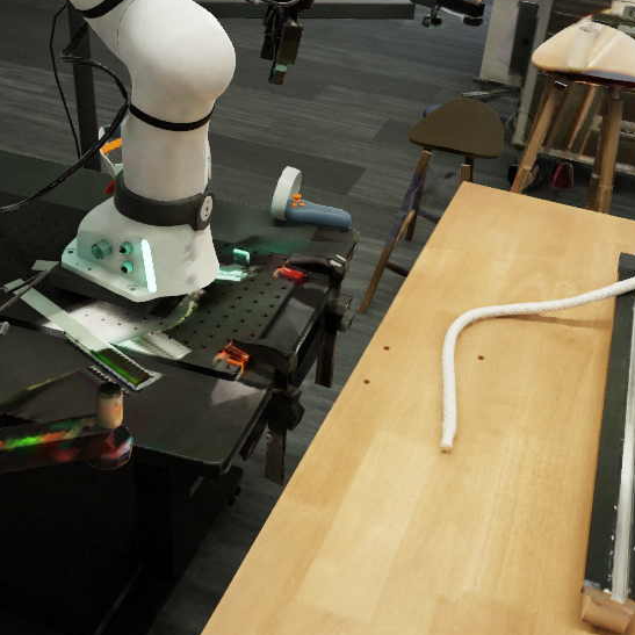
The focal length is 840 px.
Question: What's the z-distance of the stool located at 468,132 from the camera?
Answer: approximately 2.42 m

Question: What's the z-distance of the long black rail located at 628,391 from the camera?
Answer: approximately 1.07 m

Question: What's the z-distance of the hand controller located at 300,213 from the camera?
Answer: approximately 1.43 m

Question: What's the z-distance of the white rope located at 469,316 from the camera?
Answer: approximately 1.23 m

Question: What's the z-distance of the point at 58,516 from the camera?
Answer: approximately 1.61 m

